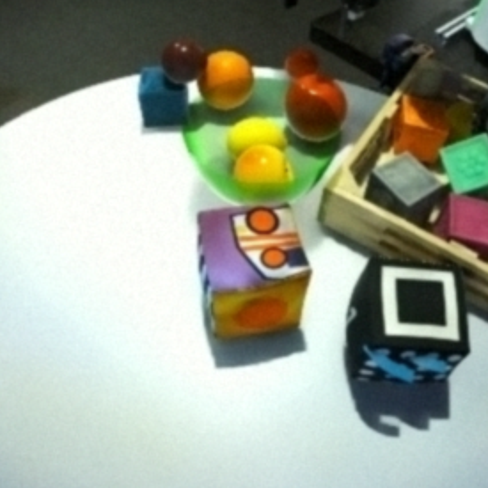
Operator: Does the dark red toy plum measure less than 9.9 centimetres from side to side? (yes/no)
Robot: Yes
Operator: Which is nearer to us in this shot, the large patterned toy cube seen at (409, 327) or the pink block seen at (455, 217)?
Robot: The large patterned toy cube
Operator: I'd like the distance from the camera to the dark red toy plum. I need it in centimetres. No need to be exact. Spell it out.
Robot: Forty-seven centimetres
